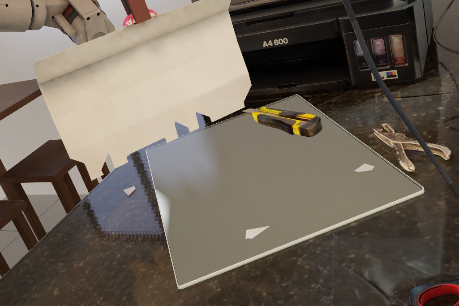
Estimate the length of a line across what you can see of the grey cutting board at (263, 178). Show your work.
Actual span ≈ 30.3 cm
Edge pixels: (161, 219), (361, 141)
Apparent span = √((361 - 161)² + (219 - 141)²) = 215 px
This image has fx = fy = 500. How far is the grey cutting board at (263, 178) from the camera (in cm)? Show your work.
Depth = focal length × actual span / apparent span = 500 × 30.3 / 215 = 70.5 cm
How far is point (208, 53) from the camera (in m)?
0.732
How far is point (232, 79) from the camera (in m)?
0.752
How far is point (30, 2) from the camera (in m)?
0.725
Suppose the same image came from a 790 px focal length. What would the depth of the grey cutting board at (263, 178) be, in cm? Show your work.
Depth = focal length × actual span / apparent span = 790 × 30.3 / 215 = 111.3 cm
